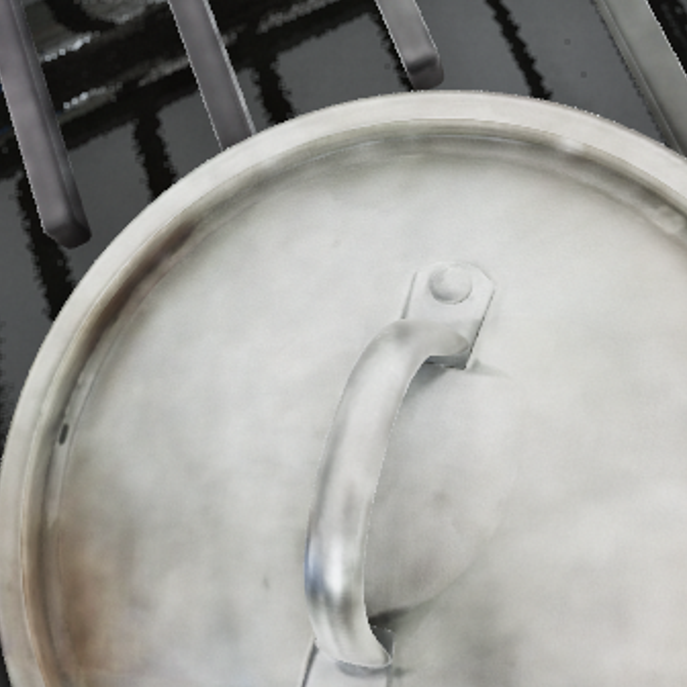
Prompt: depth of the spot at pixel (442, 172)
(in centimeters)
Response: About 27.9 cm.

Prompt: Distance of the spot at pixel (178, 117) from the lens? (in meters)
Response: Somewhere near 0.383 m.

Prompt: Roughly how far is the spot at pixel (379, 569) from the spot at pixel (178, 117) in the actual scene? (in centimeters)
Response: 19.5 cm

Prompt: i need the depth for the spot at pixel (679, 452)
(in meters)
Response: About 0.241 m.

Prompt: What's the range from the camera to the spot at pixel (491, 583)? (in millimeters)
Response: Maybe 236 mm.

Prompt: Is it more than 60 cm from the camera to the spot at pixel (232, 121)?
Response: nope

